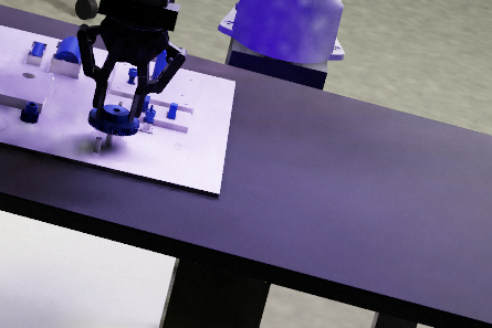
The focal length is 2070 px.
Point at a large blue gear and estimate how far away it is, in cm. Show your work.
Location: (111, 113)
Endpoints: (88, 114), (139, 125)
Apparent span = √((139 - 88)² + (125 - 114)²) = 52 px
Real span ≈ 6.2 cm
Distance from the camera = focal length × real span / apparent span = 2070 × 6.2 / 52 = 246.8 cm
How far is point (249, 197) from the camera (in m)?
2.466
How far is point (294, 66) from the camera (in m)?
2.947
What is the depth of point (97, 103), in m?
2.481
